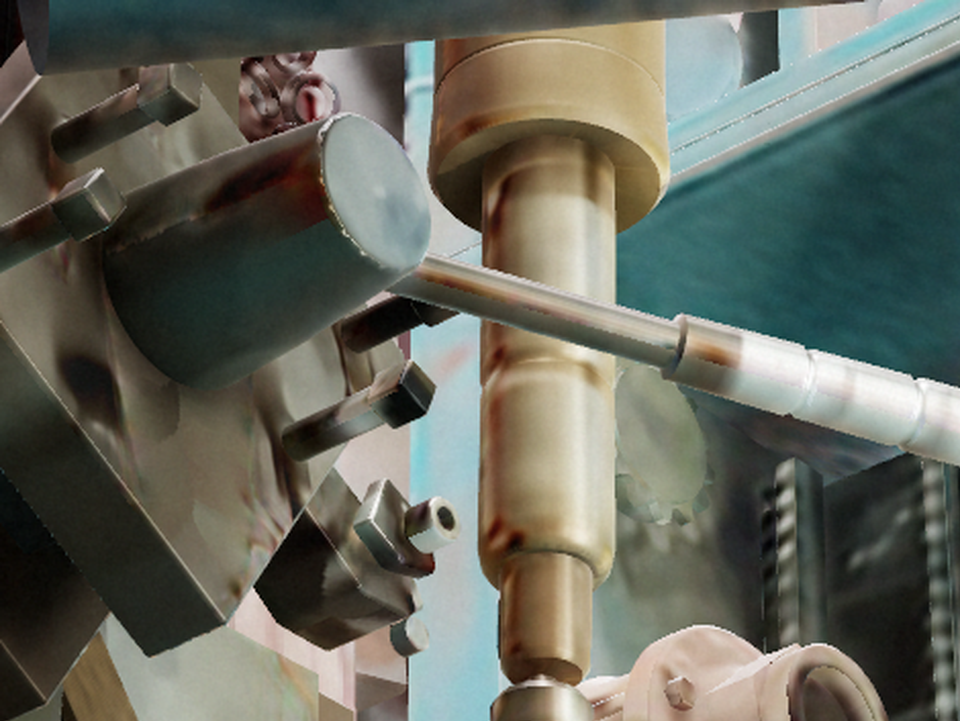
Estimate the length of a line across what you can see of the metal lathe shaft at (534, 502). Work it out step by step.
True size ≈ 3.7 cm
Opposite edges: (477, 502), (614, 502)
Size in the image = 614 − 477 = 137 px
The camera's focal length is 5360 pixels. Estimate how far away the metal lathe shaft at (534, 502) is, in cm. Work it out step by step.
Depth = focal length × true size / size in the image = 5360 × 3.7 / 137 = 144.8 cm
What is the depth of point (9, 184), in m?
1.239
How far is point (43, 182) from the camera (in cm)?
124.9
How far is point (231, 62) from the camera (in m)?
1.843
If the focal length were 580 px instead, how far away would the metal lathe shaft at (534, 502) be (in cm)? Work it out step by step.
Depth = focal length × true size / size in the image = 580 × 3.7 / 137 = 15.7 cm
